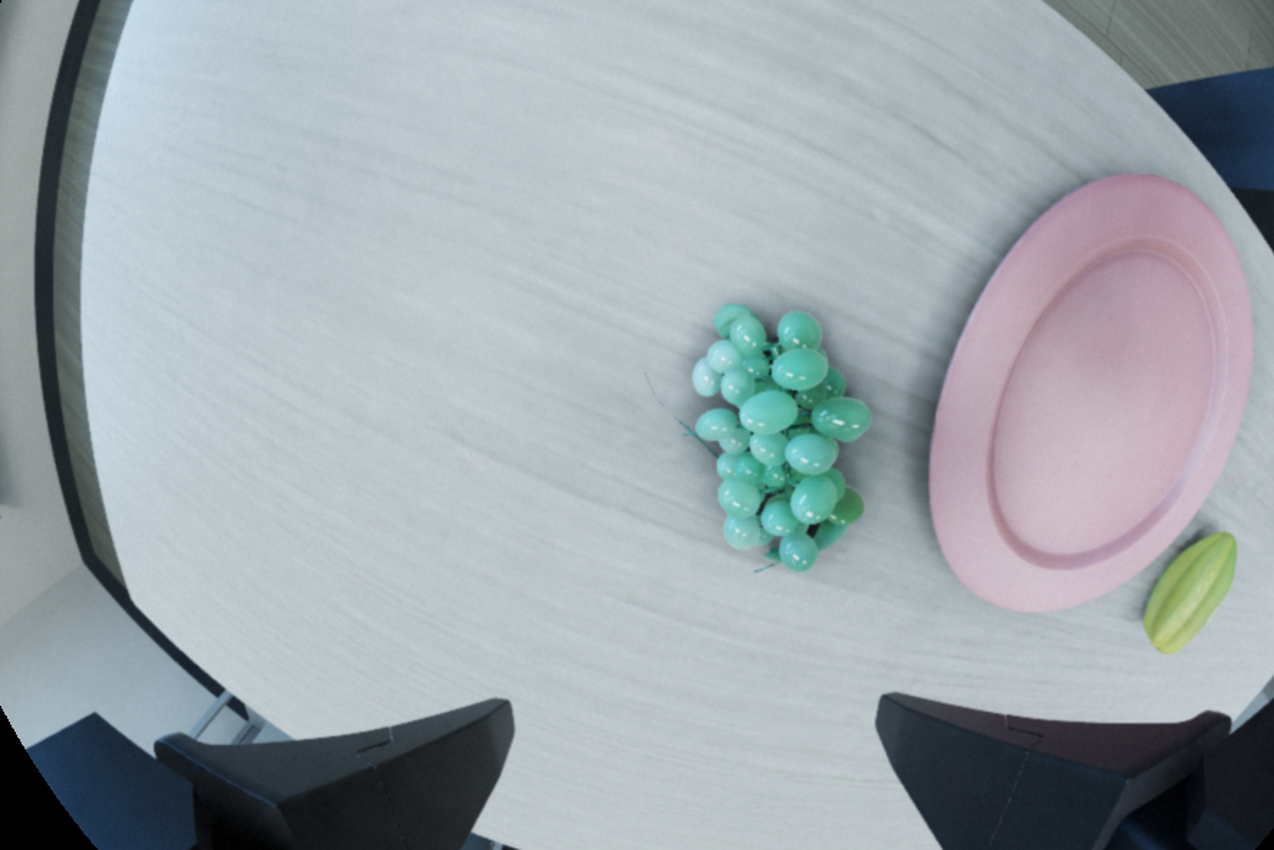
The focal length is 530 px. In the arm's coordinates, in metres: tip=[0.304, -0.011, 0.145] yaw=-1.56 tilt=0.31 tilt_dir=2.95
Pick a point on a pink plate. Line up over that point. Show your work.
Pink plate: pixel (1123, 277)
Where the gripper would land: (707, 460)
Error right in the picture: about 0.205 m
Error up in the picture: about 0.093 m
Picture right, in the arm's axes = (cos(yaw), sin(yaw)) = (cos(-1.56), sin(-1.56)) = (0.011, -1.000)
Picture up, in the arm's axes = (-sin(yaw), cos(yaw)) = (1.000, 0.011)
Move = error right * picture right + error up * picture up = 0.205 * (0.011, -1.000) + 0.093 * (1.000, 0.011) = (0.095, -0.204) m
Goal = tip + move = (0.304, -0.011) + (0.095, -0.204) = (0.399, -0.215) m
Distance to move = sqrt(0.095^2 + (-0.204)^2) = 0.225 m
Lined up before moving (within 0.02 m)? 0.225 >= 0.02, so no
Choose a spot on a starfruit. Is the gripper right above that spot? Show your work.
Starfruit: pixel (1178, 614)
Where the gripper would land: (707, 460)
Error right in the picture: about 0.326 m
Error up in the picture: about -0.117 m
Picture right, in the arm's axes = (cos(yaw), sin(yaw)) = (cos(-1.56), sin(-1.56)) = (0.011, -1.000)
Picture up, in the arm's axes = (-sin(yaw), cos(yaw)) = (1.000, 0.011)
Move = error right * picture right + error up * picture up = 0.326 * (0.011, -1.000) + (-0.117) * (1.000, 0.011) = (-0.113, -0.327) m
Goal = tip + move = (0.304, -0.011) + (-0.113, -0.327) = (0.191, -0.338) m
Distance to move = sqrt((-0.113)^2 + (-0.327)^2) = 0.346 m
Lined up (within 0.02 m)? 0.346 >= 0.02, so no
